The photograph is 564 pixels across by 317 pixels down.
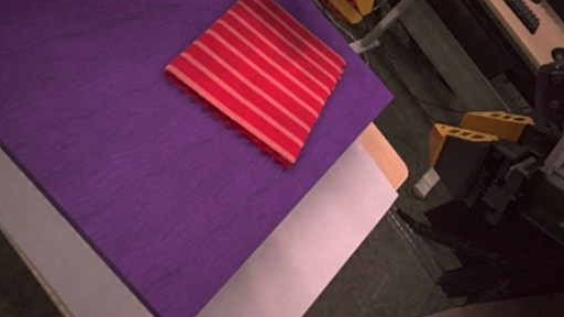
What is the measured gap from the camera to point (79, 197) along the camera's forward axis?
1.058ft

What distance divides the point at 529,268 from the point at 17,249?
1.40 metres

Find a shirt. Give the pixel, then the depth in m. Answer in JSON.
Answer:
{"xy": [273, 101], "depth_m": 0.450}

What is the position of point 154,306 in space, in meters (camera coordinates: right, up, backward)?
(-0.103, -0.120, -0.316)

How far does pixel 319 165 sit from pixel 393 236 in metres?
1.17

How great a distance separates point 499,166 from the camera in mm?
293

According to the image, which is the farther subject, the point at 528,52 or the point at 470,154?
the point at 528,52

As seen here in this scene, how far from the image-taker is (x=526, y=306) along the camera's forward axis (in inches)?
4.34

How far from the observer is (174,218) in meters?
0.35

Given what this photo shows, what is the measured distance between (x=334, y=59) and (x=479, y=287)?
1229 millimetres

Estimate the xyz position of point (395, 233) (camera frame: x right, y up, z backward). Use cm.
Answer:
(46.6, -30.9, -153.8)

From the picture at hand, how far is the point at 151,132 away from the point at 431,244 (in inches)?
59.74

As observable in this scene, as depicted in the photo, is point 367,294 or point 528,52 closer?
point 528,52

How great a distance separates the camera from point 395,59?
211.3 cm

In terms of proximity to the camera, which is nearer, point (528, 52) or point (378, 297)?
point (528, 52)

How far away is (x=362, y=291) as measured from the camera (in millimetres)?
1340

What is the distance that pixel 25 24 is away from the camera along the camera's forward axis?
0.36 metres

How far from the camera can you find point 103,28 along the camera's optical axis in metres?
0.40
